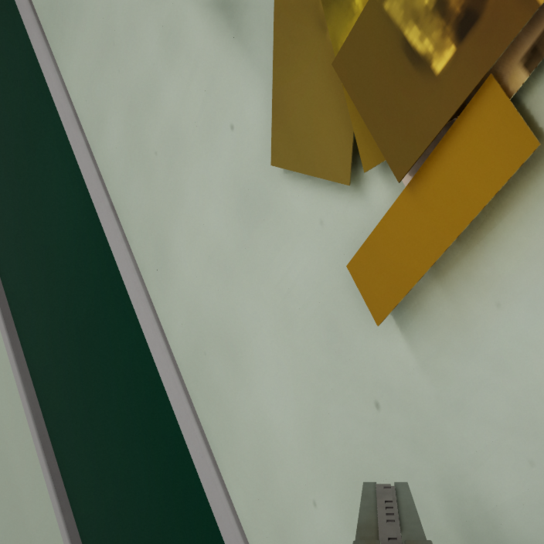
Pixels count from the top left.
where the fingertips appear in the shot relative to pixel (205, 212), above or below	below
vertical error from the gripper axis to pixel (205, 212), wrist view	0.081 metres up
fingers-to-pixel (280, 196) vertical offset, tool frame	0.087 metres up
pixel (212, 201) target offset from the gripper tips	0.078 metres left; 0.086 metres up; 0.165 metres forward
